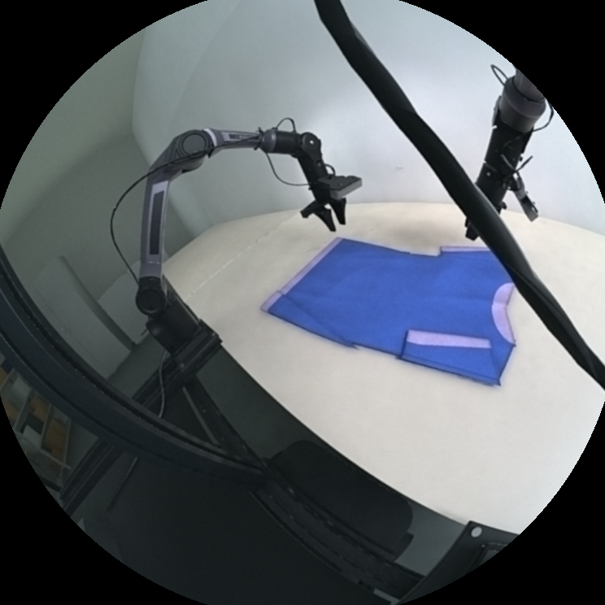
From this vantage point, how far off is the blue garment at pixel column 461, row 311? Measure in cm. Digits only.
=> 26.1
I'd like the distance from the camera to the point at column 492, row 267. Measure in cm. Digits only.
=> 28.5
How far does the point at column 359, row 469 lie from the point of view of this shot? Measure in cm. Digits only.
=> 70.7
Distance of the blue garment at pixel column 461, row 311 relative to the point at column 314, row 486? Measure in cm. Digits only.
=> 72.7
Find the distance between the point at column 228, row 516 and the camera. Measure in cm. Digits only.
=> 16.9
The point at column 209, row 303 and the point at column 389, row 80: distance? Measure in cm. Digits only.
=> 67.0
